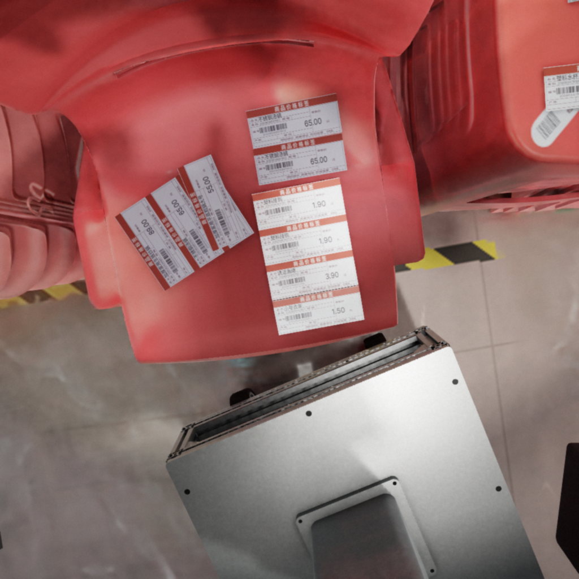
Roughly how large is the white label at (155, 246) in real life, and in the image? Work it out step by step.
Real size ≈ 9.3 cm
Edges: (129, 207), (179, 281)
Size in pixels = sqrt((179 - 129)^2 + (281 - 207)^2) = 89 px
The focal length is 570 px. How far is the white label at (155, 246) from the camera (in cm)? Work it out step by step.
Depth = focal length * real size / size in pixels = 570 * 9.3 / 89 = 59.6 cm
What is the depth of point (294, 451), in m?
0.95
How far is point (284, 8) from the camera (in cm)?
46.9
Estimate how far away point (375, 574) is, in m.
0.76
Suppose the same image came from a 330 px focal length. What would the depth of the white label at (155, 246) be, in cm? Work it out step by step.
Depth = focal length * real size / size in pixels = 330 * 9.3 / 89 = 34.5 cm
